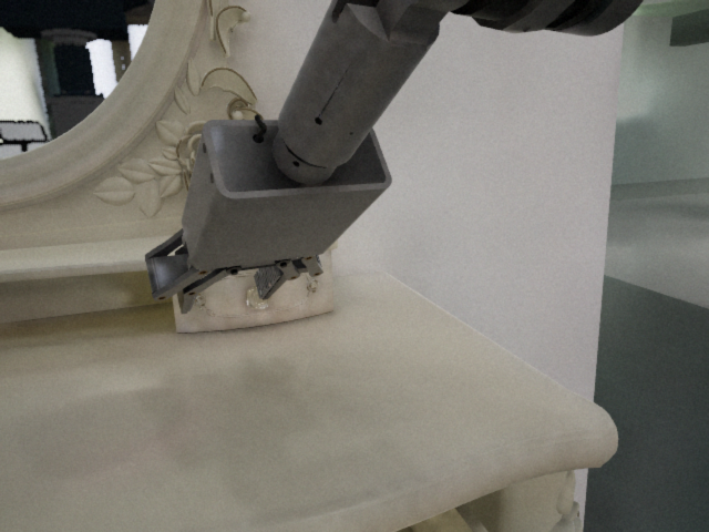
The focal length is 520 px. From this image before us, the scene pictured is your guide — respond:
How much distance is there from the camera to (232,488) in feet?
1.013

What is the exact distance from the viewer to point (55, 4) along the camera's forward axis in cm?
56.2

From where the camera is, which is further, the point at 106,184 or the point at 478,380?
the point at 106,184

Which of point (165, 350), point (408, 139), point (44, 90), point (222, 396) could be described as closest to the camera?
point (222, 396)

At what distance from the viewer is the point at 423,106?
748 millimetres

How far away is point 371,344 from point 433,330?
0.237 ft

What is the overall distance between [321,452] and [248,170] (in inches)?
7.65

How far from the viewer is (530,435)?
352 mm

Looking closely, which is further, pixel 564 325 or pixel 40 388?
pixel 564 325

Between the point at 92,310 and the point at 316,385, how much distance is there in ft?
1.177

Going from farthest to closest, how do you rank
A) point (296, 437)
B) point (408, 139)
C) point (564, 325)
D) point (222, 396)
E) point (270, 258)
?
point (564, 325)
point (408, 139)
point (222, 396)
point (296, 437)
point (270, 258)

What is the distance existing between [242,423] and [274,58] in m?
0.484

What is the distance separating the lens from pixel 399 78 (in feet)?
0.643

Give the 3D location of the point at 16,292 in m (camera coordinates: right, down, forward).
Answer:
(-0.397, 0.031, 0.605)

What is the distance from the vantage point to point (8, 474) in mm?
329

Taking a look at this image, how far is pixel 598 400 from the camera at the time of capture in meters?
1.841

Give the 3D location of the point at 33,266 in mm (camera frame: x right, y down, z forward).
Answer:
(-312, 1, 502)

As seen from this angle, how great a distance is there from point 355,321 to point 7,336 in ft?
1.252

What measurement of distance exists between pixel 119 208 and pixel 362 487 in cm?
46.4

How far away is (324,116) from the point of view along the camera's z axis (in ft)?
0.701

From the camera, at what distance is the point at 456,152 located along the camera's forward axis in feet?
2.560

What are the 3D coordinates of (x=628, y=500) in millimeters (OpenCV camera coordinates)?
(716, 612, 1349)
